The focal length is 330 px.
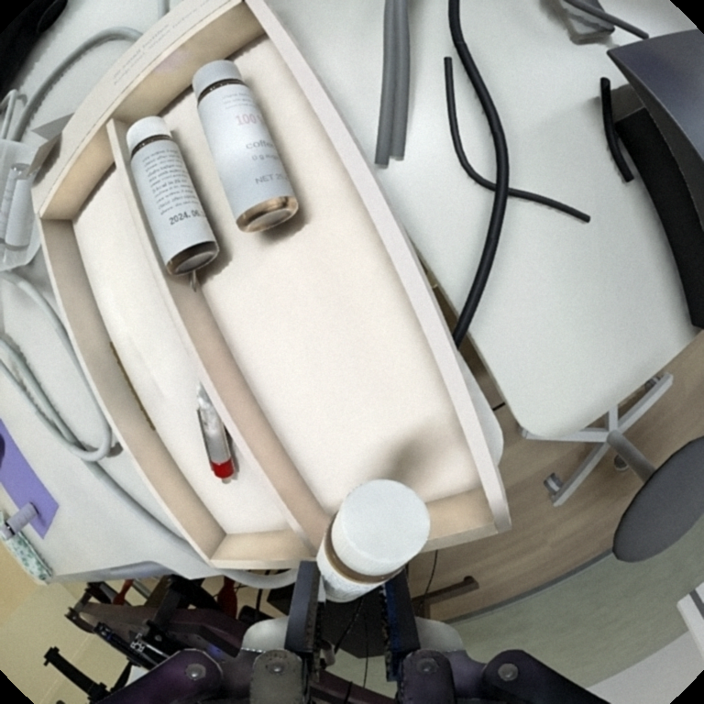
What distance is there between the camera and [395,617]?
0.223 ft

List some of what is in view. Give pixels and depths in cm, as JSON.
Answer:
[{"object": "cable", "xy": [137, 510], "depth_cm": 20.9}, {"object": "small bottle", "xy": [270, 203], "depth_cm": 9.9}]

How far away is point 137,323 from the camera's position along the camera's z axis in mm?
154

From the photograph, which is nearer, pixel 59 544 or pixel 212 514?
pixel 212 514

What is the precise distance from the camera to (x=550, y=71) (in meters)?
0.097

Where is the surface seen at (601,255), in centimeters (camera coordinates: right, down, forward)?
(12.1, -4.7, 12.1)

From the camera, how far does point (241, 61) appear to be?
0.103 metres

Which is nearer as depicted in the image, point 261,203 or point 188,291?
point 261,203

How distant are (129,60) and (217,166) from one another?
95 mm

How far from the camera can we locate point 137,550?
0.245 metres

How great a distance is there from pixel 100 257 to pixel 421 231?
0.595ft

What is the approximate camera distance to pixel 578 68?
0.303ft

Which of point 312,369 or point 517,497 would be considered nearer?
point 312,369

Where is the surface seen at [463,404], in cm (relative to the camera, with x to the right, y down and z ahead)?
(3.6, 1.7, 10.2)

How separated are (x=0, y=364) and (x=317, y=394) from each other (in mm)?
333

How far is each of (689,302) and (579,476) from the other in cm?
98.1

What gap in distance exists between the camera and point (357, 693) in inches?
11.24

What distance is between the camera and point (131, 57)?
8.5cm
